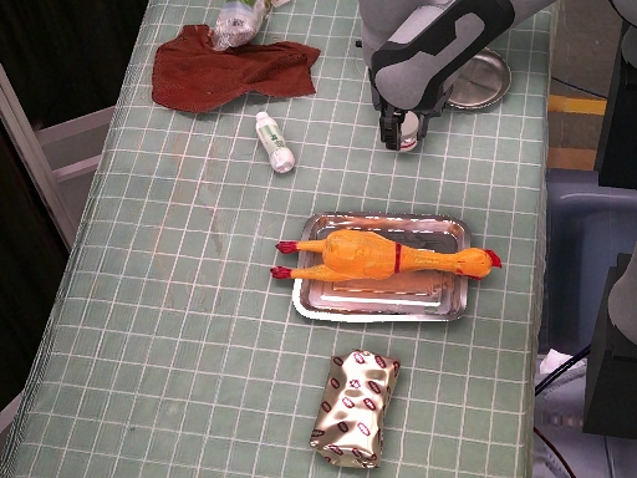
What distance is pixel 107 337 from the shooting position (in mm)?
1653

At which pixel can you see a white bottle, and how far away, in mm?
(285, 161), 1763 mm

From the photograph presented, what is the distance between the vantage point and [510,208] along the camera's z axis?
171.5 centimetres

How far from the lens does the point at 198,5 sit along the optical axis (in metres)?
2.016

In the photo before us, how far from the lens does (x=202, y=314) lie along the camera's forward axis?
1661mm

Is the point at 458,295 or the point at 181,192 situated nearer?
the point at 458,295

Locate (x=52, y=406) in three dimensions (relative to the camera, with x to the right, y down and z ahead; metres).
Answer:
(-0.382, 0.241, 1.600)

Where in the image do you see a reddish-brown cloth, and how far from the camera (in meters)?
(195, 69), 1.921 meters

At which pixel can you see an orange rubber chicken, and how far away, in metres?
[344, 248], 1.603 metres

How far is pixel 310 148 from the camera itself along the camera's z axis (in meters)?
1.812

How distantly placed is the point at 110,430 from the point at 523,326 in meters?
0.607

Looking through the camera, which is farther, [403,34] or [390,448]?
[390,448]

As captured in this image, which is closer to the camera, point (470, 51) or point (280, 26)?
point (470, 51)

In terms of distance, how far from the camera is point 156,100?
1894mm

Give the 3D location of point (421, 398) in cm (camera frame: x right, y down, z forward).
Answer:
(14.3, 22.3, 155.4)

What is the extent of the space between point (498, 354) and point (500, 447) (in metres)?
0.141

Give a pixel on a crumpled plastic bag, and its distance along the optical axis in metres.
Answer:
[230,23], 1.914 metres

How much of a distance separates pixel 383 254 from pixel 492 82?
420 mm

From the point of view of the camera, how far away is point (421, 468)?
1499 millimetres

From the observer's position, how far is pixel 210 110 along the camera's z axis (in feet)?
6.065

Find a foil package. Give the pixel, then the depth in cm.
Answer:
(360, 397), 152.3 cm

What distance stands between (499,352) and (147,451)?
514 mm
